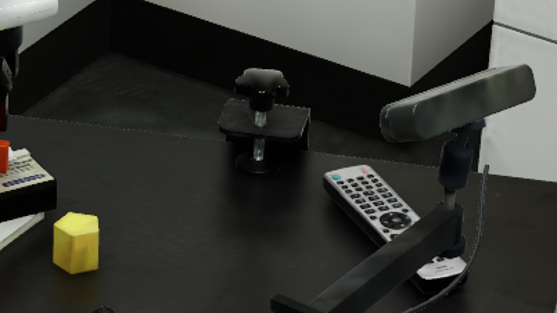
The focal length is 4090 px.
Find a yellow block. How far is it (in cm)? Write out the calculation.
Position in the image: (76, 251)
Opposite edges: (75, 213), (75, 273)
Apparent span = 273 − 213 = 60 px
Real span ≈ 5.4 cm
Depth = focal length × real span ÷ apparent span = 4090 × 5.4 ÷ 60 = 368.1 cm
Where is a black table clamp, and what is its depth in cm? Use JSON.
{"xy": [248, 126], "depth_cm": 376.7}
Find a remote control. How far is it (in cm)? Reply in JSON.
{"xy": [349, 194], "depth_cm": 370.7}
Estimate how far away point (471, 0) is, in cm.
555.8
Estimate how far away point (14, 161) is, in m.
3.70
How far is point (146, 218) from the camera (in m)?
3.70
